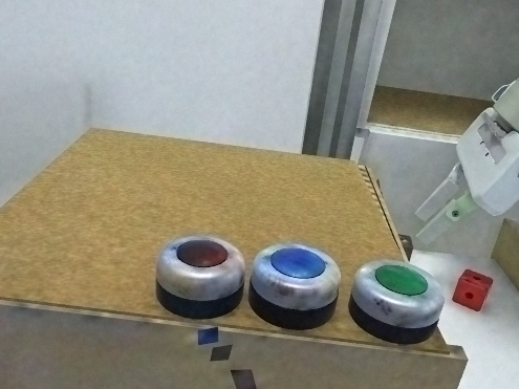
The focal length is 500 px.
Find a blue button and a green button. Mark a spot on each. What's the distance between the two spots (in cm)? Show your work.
Blue button: at (299, 269), depth ≈ 38.5 cm
Green button: at (399, 279), depth ≈ 39.3 cm
Offset in the image plane ≈ 8.0 cm
Depth offset = 39.3 - 38.5 = 0.8 cm
Distance = √(offset in the image plane² + depth offset²) = √(8.0² + 0.8²) = 8.0 cm
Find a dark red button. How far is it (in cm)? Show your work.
Pixel: (187, 254)
Edge pixels: (177, 253), (227, 253)
Span in pixels = 227 - 177 = 50 px
True span ≈ 3.9 cm
Depth = focal length · true span / span in pixels = 500 · 3.9 / 50 = 39.0 cm
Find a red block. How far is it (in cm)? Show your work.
Pixel: (478, 286)
Edge pixels: (465, 306), (479, 273)
Span in pixels = √((479 - 465)² + (306 - 273)²) = 36 px
True span ≈ 4.6 cm
Depth = focal length · true span / span in pixels = 500 · 4.6 / 36 = 63.9 cm
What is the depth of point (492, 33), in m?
1.027
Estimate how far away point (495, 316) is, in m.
0.614
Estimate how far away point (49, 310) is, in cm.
37.9
